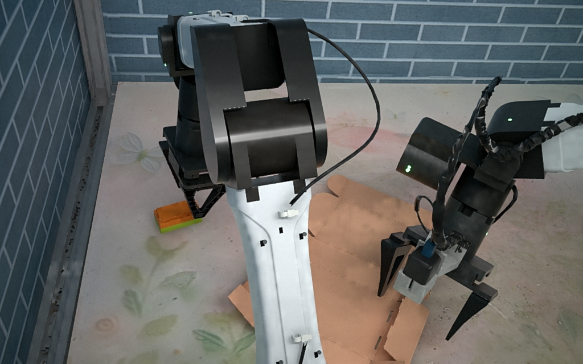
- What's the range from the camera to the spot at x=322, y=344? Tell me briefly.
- Close to 69.5 cm.
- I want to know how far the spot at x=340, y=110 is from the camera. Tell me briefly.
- The camera is 108.2 cm from the spot at x=340, y=110.
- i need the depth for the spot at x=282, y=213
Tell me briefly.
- Around 44.1 cm.
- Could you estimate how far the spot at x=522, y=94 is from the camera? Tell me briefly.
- 118.1 cm from the camera.
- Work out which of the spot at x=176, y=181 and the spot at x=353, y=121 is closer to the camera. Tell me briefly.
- The closer one is the spot at x=176, y=181.
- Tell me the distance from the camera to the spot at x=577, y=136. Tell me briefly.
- Close to 54.9 cm.
